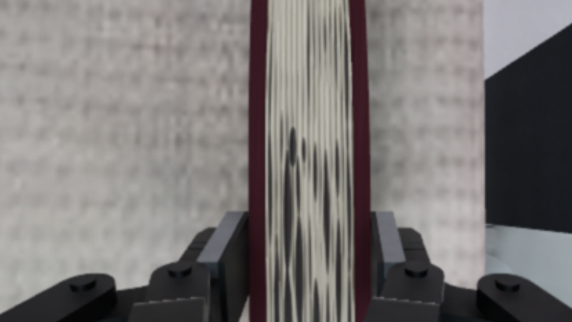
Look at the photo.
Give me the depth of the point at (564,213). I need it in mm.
Roughly 357mm.

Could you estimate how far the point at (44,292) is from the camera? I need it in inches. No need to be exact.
Close to 5in.

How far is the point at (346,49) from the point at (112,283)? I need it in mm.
It comes to 85mm.

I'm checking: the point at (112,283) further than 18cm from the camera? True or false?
False.

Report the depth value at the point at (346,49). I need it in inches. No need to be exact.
Around 6in.

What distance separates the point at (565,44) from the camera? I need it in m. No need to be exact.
About 0.36m from the camera.

